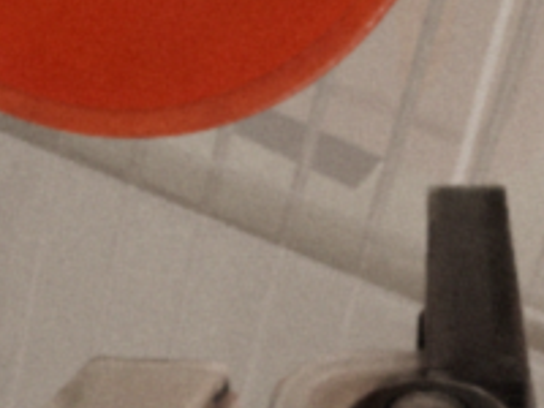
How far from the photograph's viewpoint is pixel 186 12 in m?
0.381

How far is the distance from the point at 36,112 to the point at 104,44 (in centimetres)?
2.2

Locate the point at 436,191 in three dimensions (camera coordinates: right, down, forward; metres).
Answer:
(0.014, -0.001, 0.159)

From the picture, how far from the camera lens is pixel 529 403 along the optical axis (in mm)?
129

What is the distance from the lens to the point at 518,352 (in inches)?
5.26

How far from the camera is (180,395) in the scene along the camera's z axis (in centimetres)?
11.5

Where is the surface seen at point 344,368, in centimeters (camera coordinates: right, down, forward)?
(0.5, 1.2, 13.7)

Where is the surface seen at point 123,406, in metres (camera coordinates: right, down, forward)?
(-0.009, 0.012, 0.114)

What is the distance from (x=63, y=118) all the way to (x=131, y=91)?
0.048 feet

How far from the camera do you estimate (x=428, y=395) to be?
0.401 ft

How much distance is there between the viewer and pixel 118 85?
0.369 metres

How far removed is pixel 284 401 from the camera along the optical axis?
13.3cm

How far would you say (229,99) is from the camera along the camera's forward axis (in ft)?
1.146

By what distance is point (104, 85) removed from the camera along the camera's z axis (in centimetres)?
37.0
